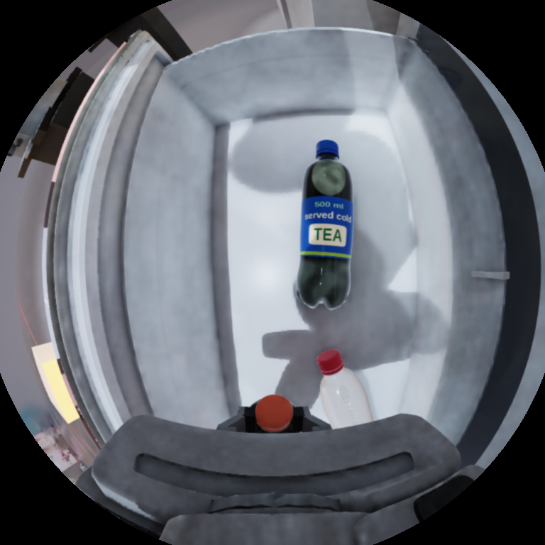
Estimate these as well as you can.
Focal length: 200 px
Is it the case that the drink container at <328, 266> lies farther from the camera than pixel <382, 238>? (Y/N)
N
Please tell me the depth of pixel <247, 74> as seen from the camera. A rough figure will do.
18 centimeters
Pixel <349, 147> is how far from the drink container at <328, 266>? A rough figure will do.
20 centimeters
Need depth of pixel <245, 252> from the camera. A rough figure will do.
28 centimeters
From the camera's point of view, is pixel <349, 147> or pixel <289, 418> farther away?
Pixel <349, 147>
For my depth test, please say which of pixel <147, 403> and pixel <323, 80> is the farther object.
Pixel <323, 80>
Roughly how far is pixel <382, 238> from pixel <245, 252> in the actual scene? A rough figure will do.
19 centimeters
